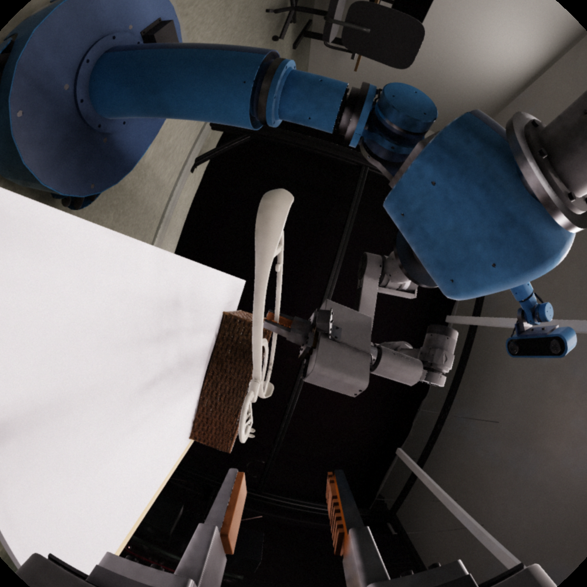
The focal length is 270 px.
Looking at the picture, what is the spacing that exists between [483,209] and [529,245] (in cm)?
7.6

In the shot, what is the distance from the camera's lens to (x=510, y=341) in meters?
0.406

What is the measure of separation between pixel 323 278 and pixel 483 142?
1.407 metres

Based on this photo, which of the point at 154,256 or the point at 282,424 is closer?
the point at 154,256

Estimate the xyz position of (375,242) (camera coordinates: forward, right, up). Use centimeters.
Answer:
(162.8, 51.6, 31.8)

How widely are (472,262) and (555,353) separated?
0.745 feet

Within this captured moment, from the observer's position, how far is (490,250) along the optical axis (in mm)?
297

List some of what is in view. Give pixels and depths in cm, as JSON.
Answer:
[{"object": "plastic hanger", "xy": [267, 234], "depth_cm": 24.8}]

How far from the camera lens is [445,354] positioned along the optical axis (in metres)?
0.398

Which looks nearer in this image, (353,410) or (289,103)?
(289,103)

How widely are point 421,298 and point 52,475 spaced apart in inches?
73.07

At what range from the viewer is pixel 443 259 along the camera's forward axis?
1.305ft

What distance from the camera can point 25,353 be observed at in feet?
0.350

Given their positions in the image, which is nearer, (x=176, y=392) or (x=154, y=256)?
(x=154, y=256)

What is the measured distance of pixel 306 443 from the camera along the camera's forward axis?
1.651 meters

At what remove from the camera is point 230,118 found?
38.8 cm

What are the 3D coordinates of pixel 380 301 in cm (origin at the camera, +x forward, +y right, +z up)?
(165.4, 54.6, -5.0)

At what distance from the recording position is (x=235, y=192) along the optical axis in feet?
5.322
